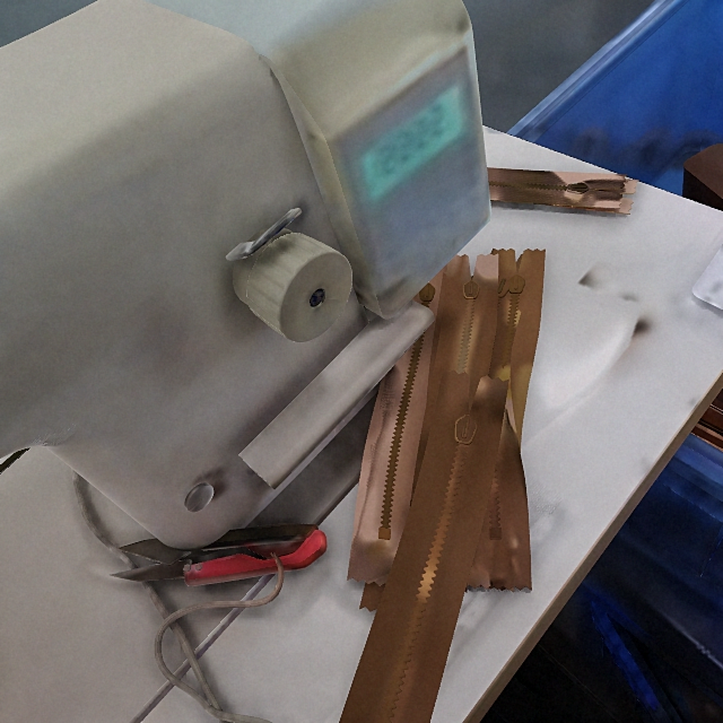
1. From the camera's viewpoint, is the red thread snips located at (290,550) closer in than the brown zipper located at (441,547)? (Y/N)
N.
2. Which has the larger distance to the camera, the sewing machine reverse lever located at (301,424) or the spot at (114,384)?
The sewing machine reverse lever located at (301,424).
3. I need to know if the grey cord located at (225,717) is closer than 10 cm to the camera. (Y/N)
N.
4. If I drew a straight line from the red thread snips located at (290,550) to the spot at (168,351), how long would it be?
Approximately 13.2 cm.
